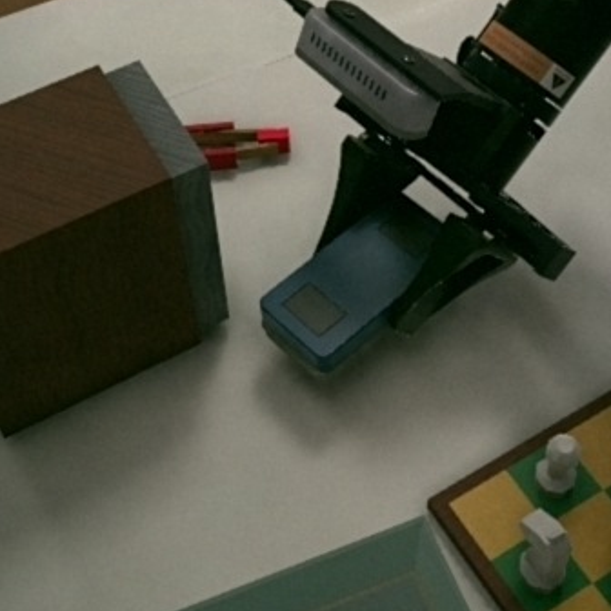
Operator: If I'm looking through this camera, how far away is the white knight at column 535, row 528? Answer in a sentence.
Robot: It's roughly 22.9 inches from the lens.
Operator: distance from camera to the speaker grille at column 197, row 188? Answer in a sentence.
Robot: It's 23.5 inches away.
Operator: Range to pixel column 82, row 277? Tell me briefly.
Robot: Approximately 23.6 inches.
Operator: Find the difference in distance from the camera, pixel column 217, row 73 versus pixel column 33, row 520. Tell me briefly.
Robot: By about 6.6 inches.
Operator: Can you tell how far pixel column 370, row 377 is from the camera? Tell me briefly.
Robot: Roughly 27.1 inches.
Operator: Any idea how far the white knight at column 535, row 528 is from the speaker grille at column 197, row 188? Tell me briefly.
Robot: Straight line: 9.0 inches.
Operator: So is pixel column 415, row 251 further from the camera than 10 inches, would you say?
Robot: Yes.
